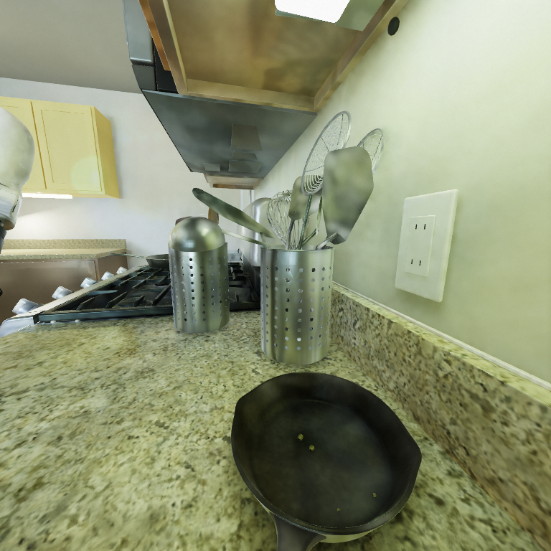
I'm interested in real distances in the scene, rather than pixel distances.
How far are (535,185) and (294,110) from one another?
0.511m

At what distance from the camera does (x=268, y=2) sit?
1.007 ft

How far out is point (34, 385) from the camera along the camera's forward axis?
0.310 metres

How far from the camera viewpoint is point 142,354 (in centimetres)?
38.8

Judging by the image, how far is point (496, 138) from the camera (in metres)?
0.194

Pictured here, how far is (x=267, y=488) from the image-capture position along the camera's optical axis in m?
0.185

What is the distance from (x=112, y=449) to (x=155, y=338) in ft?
0.786

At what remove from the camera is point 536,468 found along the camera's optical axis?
155 mm

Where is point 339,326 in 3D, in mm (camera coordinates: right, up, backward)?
(115, -92, -415)

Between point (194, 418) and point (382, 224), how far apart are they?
34.9cm

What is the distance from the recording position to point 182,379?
324 millimetres

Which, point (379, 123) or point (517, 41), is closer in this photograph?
point (517, 41)

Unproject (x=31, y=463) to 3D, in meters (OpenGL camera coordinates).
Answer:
(-0.218, -0.168, -0.207)

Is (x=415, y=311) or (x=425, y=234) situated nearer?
(x=425, y=234)

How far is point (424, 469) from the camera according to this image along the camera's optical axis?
0.205 m

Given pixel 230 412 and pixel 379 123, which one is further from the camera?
pixel 379 123

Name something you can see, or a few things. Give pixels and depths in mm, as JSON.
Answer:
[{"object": "silver utensil holder", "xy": [196, 325], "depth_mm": 462}, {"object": "steel turner", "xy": [339, 212], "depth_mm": 290}, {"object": "black frying pan", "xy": [354, 462], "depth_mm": 206}, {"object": "silver wire strainer", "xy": [349, 127], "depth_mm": 259}, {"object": "silver ladle", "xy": [207, 236], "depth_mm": 314}]

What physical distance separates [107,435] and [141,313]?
35.8cm
